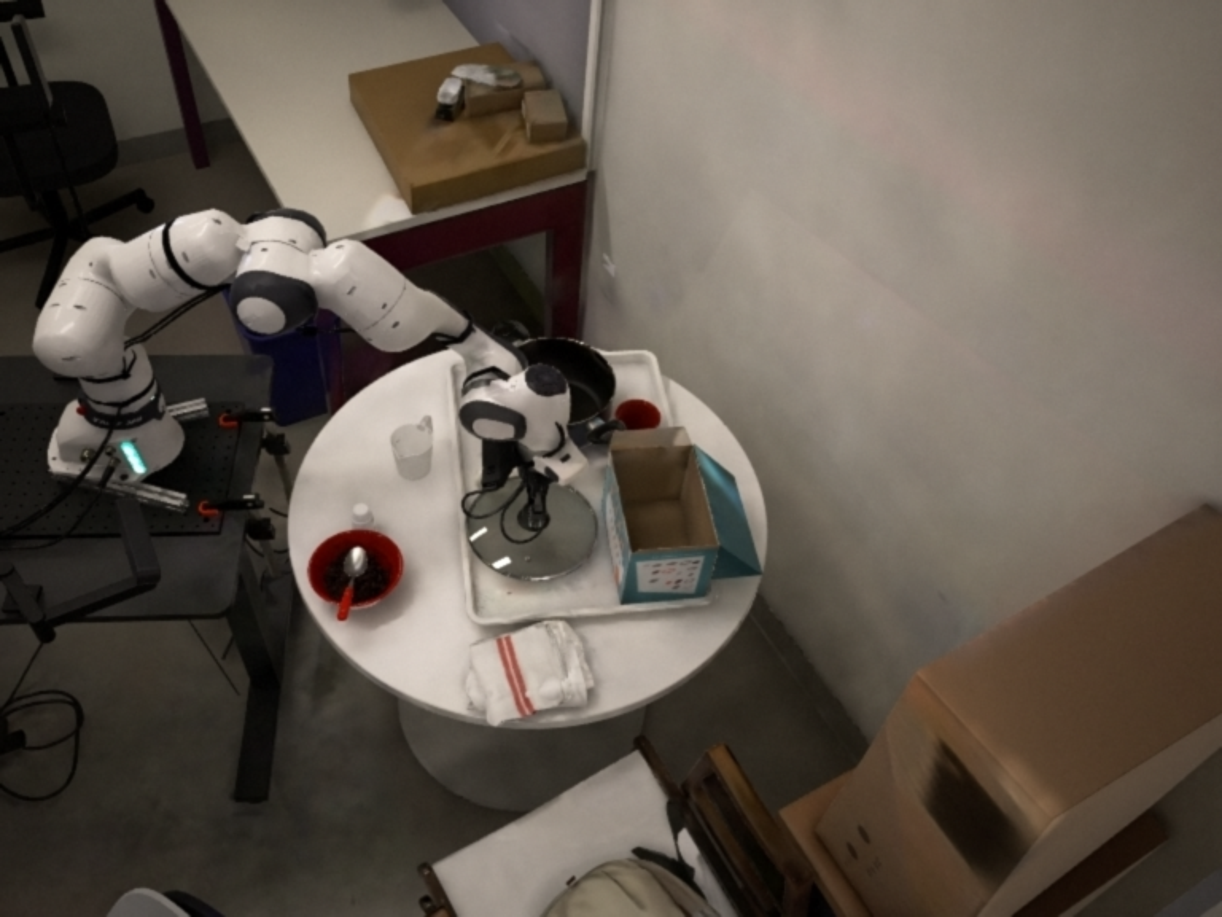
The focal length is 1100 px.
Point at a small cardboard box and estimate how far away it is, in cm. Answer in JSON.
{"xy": [497, 96], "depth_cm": 278.1}
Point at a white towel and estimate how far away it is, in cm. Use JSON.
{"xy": [502, 663], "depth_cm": 184.1}
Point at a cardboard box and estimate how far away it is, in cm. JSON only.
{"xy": [670, 473], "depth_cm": 208.1}
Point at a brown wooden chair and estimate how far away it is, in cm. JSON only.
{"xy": [753, 850], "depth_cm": 178.9}
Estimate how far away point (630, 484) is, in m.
2.089
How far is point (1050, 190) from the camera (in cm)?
158.2
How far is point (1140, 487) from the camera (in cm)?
161.6
